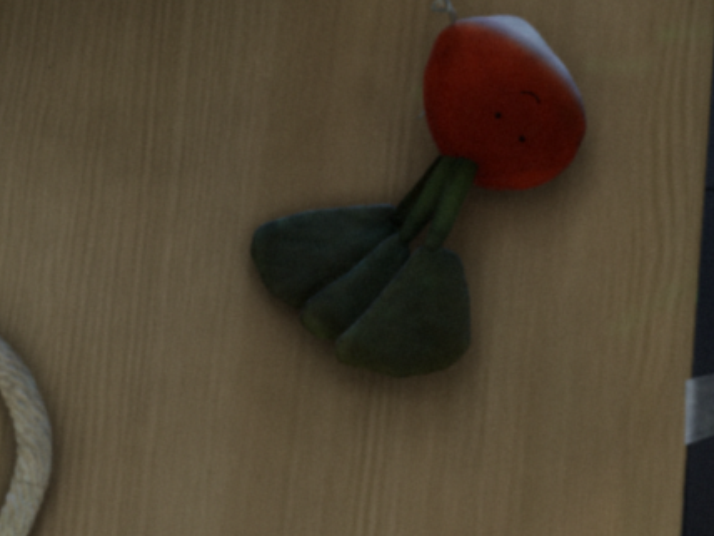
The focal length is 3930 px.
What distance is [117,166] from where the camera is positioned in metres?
1.905

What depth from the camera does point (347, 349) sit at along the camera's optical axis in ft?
6.007

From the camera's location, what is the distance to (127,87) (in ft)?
6.299

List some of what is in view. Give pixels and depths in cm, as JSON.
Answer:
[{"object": "white rope", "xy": [5, 369], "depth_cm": 184.9}]

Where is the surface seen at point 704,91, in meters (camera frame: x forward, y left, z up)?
(1.914, -0.170, 0.086)

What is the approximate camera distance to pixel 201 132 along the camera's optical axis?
1.910m

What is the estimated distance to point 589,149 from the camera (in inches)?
74.94

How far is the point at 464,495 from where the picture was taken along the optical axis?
72.39 inches

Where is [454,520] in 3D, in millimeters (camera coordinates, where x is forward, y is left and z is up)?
(1834, -46, -118)

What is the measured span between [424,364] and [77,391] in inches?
6.58

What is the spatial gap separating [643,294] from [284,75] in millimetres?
208

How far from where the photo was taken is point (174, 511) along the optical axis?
6.031 ft

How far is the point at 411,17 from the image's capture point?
1932mm

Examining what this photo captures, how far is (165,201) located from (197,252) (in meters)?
0.031

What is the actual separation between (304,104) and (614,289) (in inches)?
7.02
